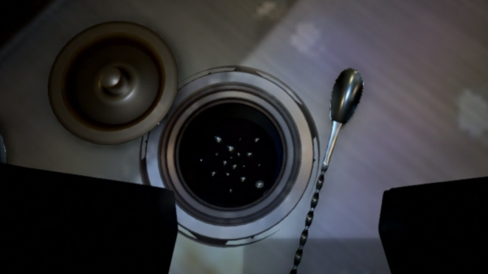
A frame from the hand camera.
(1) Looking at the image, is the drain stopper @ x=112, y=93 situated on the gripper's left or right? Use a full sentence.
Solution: The lateral correction needed for the drain stopper @ x=112, y=93 is to the left.
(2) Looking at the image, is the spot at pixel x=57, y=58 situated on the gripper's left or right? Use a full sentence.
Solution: The lateral correction needed for the spot at pixel x=57, y=58 is to the left.
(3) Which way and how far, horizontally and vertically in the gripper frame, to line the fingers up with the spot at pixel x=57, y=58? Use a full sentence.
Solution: The sideways and vertical offset from the gripper's axis to the spot at pixel x=57, y=58 is 13.6 centimetres left and 4.7 centimetres down.
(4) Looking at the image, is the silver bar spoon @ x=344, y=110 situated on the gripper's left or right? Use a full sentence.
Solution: The lateral correction needed for the silver bar spoon @ x=344, y=110 is to the right.
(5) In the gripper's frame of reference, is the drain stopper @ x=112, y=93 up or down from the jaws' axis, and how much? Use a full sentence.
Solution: The TCP, moving up or down in the gripper's own frame to center on the drain stopper @ x=112, y=93, needs to go 6.8 centimetres down.
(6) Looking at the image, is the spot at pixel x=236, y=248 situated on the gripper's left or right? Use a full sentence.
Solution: The lateral correction needed for the spot at pixel x=236, y=248 is to the left.
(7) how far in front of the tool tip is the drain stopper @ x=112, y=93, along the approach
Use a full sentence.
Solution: The gripper's remaining advance to be level with the drain stopper @ x=112, y=93 is 17.9 centimetres.
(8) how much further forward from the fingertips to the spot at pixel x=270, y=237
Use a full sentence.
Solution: In the gripper's forward direction, the gap from the tips to the spot at pixel x=270, y=237 measures 12.5 centimetres.
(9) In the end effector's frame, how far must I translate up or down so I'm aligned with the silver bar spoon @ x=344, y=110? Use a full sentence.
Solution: The up/down offset of the silver bar spoon @ x=344, y=110 from the tool axis, in the end effector's frame, is 7.9 centimetres down.
